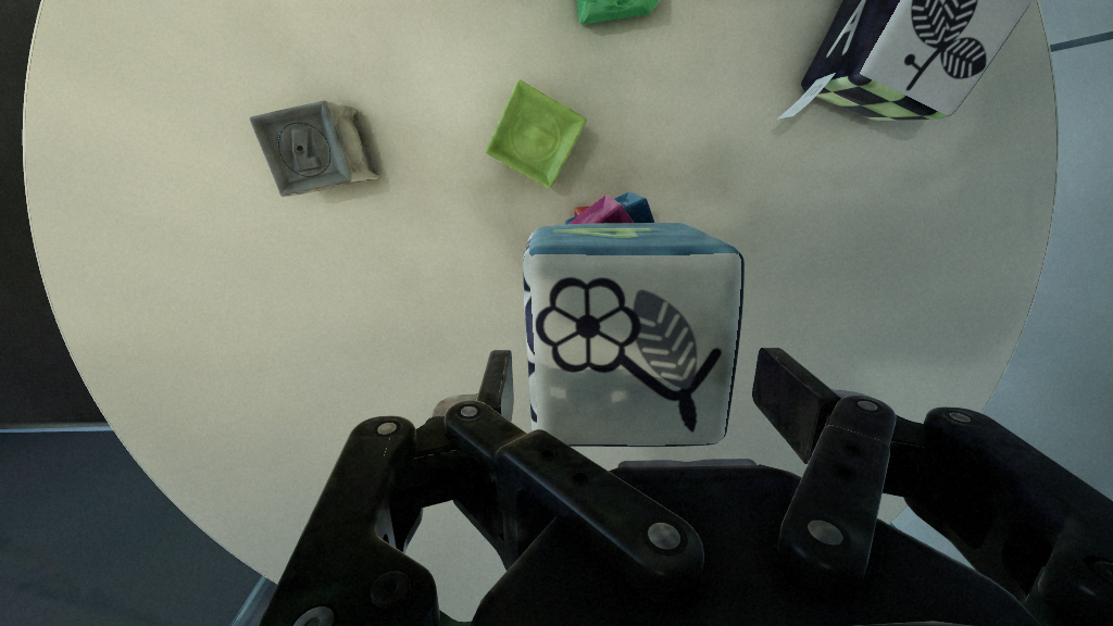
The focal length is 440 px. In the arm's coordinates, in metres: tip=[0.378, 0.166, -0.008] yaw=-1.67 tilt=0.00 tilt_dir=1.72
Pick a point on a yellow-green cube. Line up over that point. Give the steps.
Yellow-green cube: at (538, 128)
Spot straight below the gripper: (606, 301)
Gap right in the picture ≈ -0.035 m
Gap up in the picture ≈ 0.092 m
Picture right, in the arm's axes = (cos(yaw), sin(yaw)) = (cos(-1.67), sin(-1.67)) = (-0.099, -0.995)
Picture up, in the arm's axes = (-sin(yaw), cos(yaw)) = (0.995, -0.099)
Move = gap right × picture right + gap up × picture up = -0.035 × (-0.099, -0.995) + 0.092 × (0.995, -0.099) = (0.095, 0.026) m
Goal = tip + move = (0.378, 0.166) + (0.095, 0.026) = (0.473, 0.192) m
Distance to move = √(0.095² + 0.026²) = 0.098 m
Already lined up (within 0.02 m)? 0.098 ≥ 0.02, so no
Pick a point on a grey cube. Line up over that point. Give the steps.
Grey cube: at (286, 139)
Spot straight below the gripper: (606, 301)
Gap right in the picture ≈ -0.214 m
Gap up in the picture ≈ 0.087 m
Picture right, in the arm's axes = (cos(yaw), sin(yaw)) = (cos(-1.67), sin(-1.67)) = (-0.099, -0.995)
Picture up, in the arm's axes = (-sin(yaw), cos(yaw)) = (0.995, -0.099)
Move = gap right × picture right + gap up × picture up = -0.214 × (-0.099, -0.995) + 0.087 × (0.995, -0.099) = (0.108, 0.204) m
Goal = tip + move = (0.378, 0.166) + (0.108, 0.204) = (0.486, 0.370) m
Distance to move = √(0.108² + 0.204²) = 0.231 m
Already lined up (within 0.02 m)? 0.231 ≥ 0.02, so no
